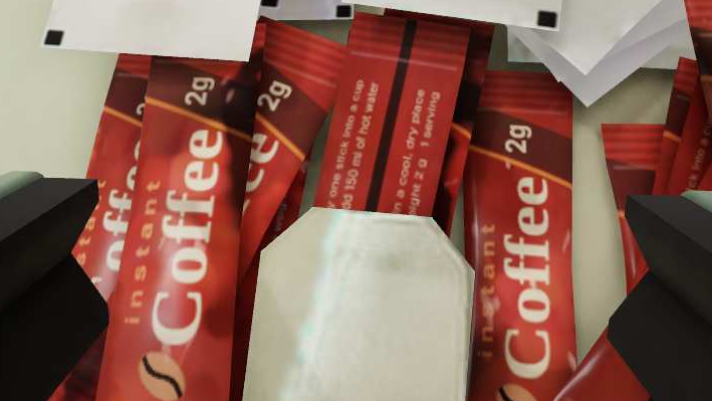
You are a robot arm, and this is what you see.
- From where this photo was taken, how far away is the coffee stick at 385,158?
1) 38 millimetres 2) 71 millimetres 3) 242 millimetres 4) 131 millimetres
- 4
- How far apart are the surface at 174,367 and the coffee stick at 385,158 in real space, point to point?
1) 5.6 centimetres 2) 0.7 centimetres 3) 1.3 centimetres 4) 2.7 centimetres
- 1
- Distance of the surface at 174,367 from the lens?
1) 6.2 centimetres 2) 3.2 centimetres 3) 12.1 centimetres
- 3
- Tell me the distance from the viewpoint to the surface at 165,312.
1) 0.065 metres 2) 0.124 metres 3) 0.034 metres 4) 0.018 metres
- 2
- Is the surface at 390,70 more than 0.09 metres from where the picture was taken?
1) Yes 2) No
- 1
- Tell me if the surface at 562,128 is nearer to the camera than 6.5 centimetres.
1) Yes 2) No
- 2
